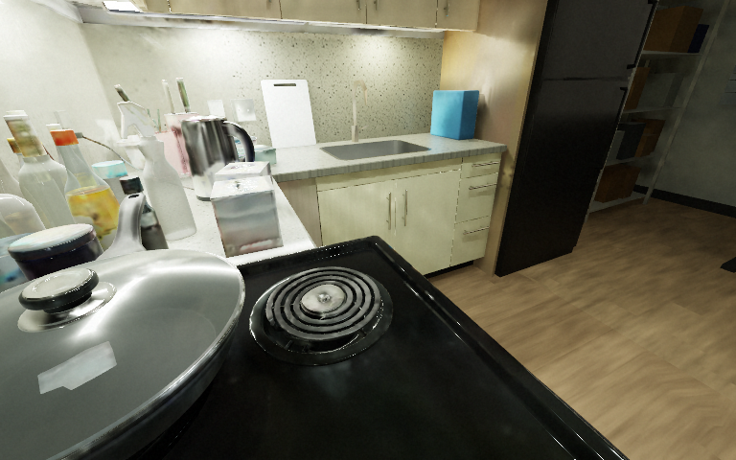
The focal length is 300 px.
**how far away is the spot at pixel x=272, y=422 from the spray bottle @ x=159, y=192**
58 centimetres

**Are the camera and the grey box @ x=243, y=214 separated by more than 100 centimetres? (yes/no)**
no

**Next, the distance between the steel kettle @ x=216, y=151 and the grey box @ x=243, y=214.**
40 centimetres

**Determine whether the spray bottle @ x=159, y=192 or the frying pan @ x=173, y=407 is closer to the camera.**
the frying pan

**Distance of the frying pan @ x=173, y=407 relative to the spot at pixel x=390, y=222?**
135 centimetres

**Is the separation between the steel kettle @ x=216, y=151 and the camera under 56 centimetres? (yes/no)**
no

